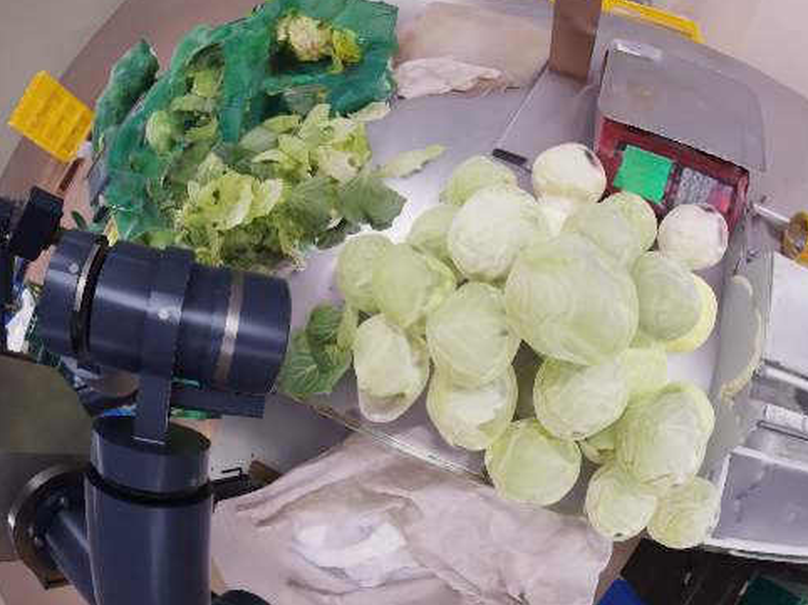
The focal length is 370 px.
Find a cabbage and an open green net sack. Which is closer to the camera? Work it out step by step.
Cabbage: pixel (458, 330), depth: about 39.1 cm
Open green net sack: pixel (262, 76), depth: about 79.8 cm
Compare the depths: 39.1 < 79.8
Closer to the camera: cabbage
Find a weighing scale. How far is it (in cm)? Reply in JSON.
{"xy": [713, 96], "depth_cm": 42.0}
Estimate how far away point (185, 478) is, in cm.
16.1
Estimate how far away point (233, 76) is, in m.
0.792
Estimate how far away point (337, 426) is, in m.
1.053
